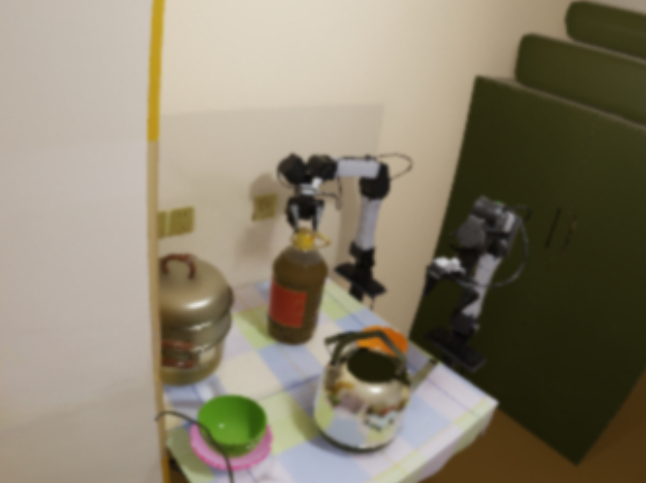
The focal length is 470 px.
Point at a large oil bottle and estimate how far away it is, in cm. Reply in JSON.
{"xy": [282, 319], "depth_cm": 128.3}
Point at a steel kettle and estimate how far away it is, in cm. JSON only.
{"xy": [367, 406], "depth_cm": 89.6}
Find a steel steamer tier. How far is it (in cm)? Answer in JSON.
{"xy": [189, 336], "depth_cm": 103.9}
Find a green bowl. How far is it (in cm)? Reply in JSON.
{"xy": [235, 427], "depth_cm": 96.6}
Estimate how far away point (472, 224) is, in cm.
95.1
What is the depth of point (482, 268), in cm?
121.7
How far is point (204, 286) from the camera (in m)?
1.090
